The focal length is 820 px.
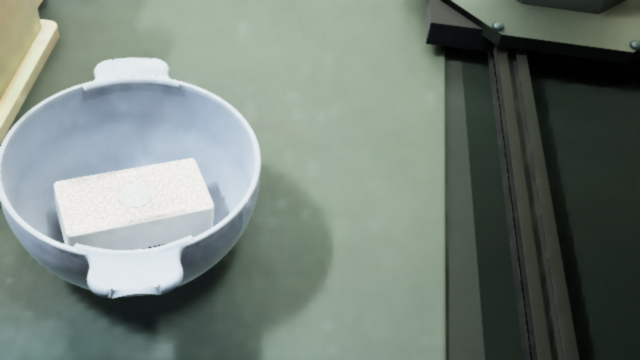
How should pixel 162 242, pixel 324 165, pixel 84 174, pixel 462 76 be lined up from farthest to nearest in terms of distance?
pixel 462 76 > pixel 324 165 > pixel 84 174 > pixel 162 242

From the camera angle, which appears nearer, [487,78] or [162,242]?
[162,242]

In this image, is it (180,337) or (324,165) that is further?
(324,165)

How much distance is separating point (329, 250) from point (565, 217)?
138mm

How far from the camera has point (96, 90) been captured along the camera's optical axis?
1.373 feet

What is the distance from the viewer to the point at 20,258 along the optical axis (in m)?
0.402

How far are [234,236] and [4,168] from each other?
11.1 centimetres

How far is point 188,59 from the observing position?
52.3 cm

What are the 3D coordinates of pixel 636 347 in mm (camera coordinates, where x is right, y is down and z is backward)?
(155, 82, -400)

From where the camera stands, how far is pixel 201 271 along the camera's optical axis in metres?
0.373

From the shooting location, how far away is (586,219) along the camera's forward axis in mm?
458

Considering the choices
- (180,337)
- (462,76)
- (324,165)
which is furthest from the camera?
(462,76)

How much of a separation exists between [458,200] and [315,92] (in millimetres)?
117

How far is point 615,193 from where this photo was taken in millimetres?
475

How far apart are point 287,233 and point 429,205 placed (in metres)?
0.082

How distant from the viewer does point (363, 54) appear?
54.4 cm

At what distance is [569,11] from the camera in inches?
21.45

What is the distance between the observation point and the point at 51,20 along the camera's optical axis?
538 millimetres

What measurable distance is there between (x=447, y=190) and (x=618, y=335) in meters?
0.119

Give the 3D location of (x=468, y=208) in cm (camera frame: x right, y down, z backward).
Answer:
(8.3, 1.6, -45.5)

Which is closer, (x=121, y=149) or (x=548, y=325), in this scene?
(x=548, y=325)

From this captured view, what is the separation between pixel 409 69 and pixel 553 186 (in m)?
0.125

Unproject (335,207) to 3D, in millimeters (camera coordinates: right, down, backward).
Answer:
(8, 15, -445)
